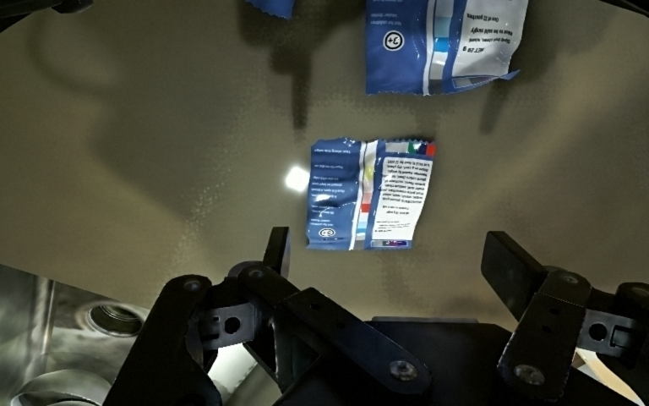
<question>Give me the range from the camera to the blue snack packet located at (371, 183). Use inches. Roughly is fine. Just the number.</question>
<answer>8</answer>
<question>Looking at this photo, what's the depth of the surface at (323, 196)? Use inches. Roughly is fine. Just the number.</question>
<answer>8</answer>
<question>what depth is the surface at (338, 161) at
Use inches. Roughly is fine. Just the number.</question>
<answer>8</answer>
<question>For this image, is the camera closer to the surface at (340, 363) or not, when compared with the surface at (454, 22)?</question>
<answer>Yes.</answer>
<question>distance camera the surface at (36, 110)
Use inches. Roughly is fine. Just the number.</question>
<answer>7</answer>
